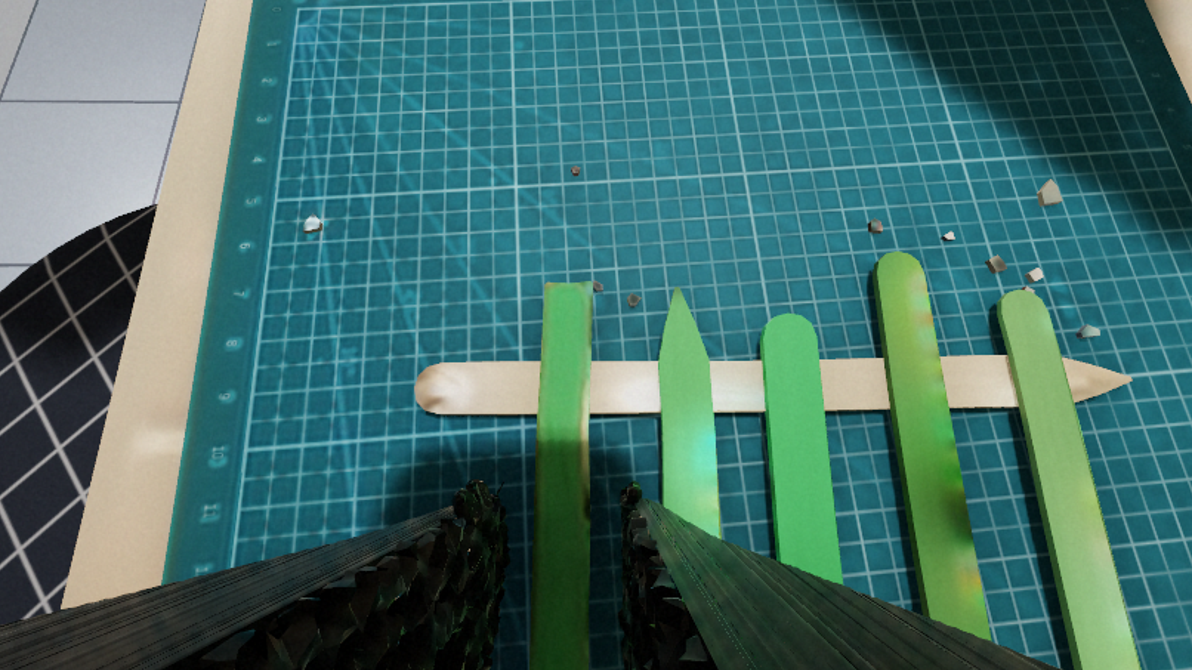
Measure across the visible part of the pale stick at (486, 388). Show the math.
True size ~ 2.3 cm
Edge pixels: (414, 388), (537, 388)
Apparent size = 537 - 414 = 123 px
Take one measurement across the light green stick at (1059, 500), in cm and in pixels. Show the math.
True size ~ 1.1 cm
Edge pixels: (1039, 506), (1097, 491)
Apparent size = sqrt((1097 - 1039)**2 + (506 - 491)**2) = 60 px
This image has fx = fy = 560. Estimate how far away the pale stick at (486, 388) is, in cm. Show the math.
Depth = focal length * true size / apparent size = 560 * 2.3 / 123 = 10.5 cm
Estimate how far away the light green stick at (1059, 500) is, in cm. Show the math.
Depth = focal length * true size / apparent size = 560 * 1.1 / 60 = 10.3 cm
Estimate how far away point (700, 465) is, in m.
0.10
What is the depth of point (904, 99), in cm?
12.9
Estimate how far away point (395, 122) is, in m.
0.12
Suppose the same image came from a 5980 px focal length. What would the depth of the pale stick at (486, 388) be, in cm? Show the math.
Depth = focal length * true size / apparent size = 5980 * 2.3 / 123 = 111.8 cm
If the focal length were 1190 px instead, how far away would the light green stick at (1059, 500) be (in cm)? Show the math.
Depth = focal length * true size / apparent size = 1190 * 1.1 / 60 = 21.8 cm
